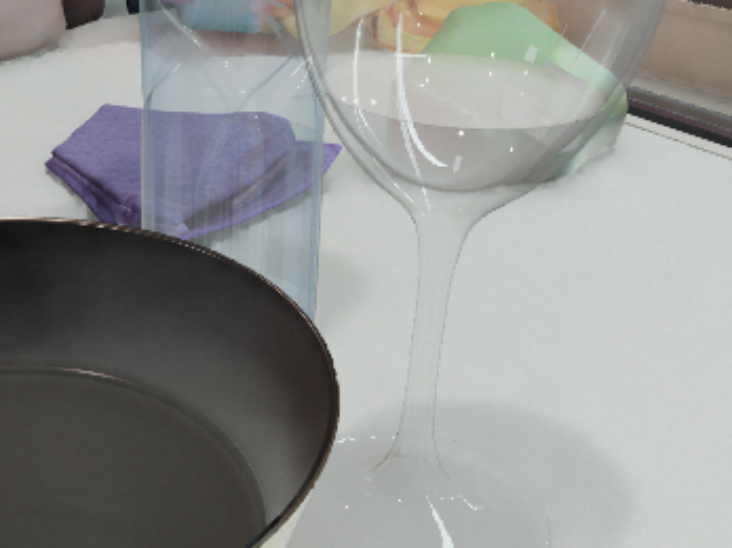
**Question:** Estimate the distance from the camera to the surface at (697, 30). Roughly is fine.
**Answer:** From the lens, the surface at (697, 30) is about 28 inches away.

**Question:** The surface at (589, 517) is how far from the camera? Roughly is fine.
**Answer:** From where the picture was taken, the surface at (589, 517) is about 12 inches away.

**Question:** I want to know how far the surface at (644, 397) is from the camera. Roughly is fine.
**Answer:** In camera coordinates, the surface at (644, 397) has a depth of 14 inches.

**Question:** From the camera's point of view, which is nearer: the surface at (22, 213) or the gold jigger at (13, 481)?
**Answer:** Of the gold jigger at (13, 481) and the surface at (22, 213), the one nearer the lens is the gold jigger at (13, 481).

